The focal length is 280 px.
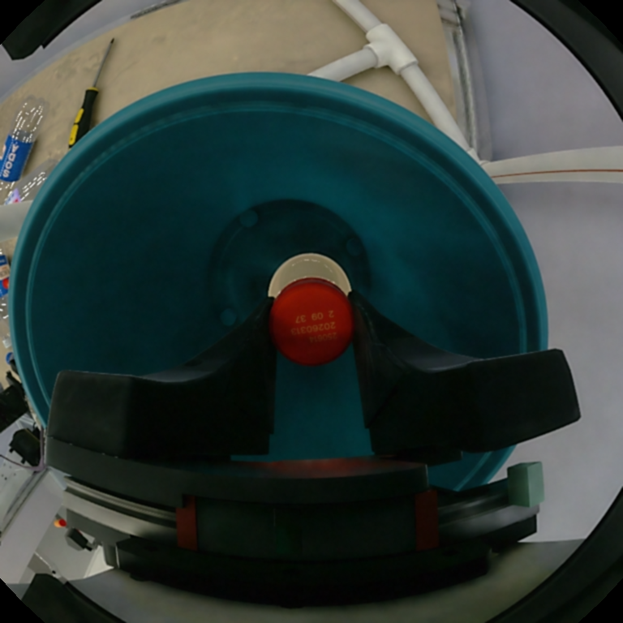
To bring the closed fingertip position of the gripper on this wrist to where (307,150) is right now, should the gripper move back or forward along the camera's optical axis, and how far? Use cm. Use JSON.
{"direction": "back", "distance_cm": 4.0}

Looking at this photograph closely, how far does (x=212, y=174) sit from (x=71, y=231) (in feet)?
0.257

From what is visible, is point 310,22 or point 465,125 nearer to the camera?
point 310,22

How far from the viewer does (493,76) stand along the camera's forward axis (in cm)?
24.2

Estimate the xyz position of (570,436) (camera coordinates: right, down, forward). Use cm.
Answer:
(27.6, 13.2, 18.9)

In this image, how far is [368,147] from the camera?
7.6 centimetres

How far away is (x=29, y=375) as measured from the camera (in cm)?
8.7

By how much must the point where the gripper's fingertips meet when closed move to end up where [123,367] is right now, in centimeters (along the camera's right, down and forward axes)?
(-13.5, 5.1, 2.9)

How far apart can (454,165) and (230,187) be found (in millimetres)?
159

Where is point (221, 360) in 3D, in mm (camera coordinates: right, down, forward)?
(-25, 14, 77)

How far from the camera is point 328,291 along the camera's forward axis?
0.399 feet

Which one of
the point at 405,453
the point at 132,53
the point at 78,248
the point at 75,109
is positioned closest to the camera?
the point at 405,453

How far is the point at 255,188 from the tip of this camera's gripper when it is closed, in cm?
11.7

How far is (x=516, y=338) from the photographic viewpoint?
91 millimetres

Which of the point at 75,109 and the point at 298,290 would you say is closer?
the point at 298,290

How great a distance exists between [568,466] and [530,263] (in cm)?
30.0

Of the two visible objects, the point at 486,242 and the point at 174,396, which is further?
the point at 486,242

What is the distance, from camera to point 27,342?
8.4 cm

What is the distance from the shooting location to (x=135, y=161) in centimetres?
7.8

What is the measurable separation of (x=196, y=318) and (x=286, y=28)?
0.388 metres

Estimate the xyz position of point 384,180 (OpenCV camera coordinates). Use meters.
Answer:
(0.030, -0.053, 0.103)

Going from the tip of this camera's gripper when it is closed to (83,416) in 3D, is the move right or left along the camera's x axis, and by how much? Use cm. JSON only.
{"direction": "left", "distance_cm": 3.4}

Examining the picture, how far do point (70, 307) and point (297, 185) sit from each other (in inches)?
6.84

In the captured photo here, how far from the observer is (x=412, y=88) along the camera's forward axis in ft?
0.815

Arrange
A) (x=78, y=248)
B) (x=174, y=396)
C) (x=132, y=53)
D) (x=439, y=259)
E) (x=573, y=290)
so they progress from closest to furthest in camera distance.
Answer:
1. (x=174, y=396)
2. (x=78, y=248)
3. (x=439, y=259)
4. (x=573, y=290)
5. (x=132, y=53)

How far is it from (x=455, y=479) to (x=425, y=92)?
37.3 centimetres

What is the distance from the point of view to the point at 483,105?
0.282 meters
